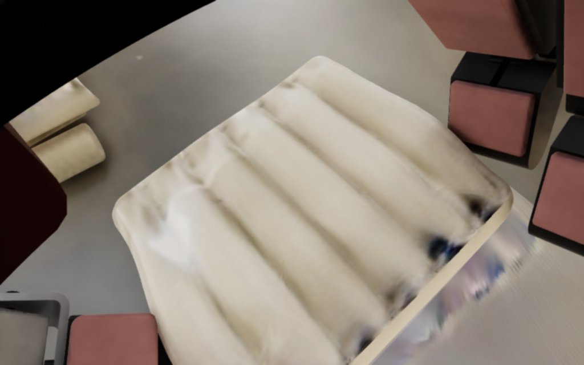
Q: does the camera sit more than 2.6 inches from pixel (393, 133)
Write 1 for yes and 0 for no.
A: 1
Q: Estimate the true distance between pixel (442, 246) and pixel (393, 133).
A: about 1.5 inches
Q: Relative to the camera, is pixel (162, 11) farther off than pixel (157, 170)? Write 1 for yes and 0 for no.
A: 0
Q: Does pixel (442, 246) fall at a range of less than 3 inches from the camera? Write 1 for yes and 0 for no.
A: 0
